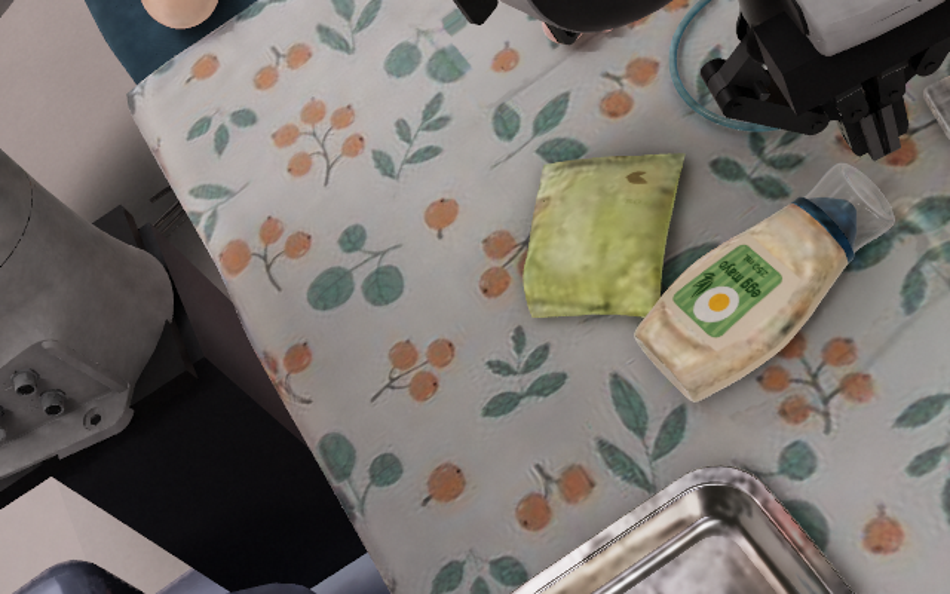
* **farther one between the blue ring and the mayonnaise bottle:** The blue ring.
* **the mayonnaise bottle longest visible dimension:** 0.158 m.
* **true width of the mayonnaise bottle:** 0.065 m.
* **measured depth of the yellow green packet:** 0.920 m.
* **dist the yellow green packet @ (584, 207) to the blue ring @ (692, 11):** 0.166 m.
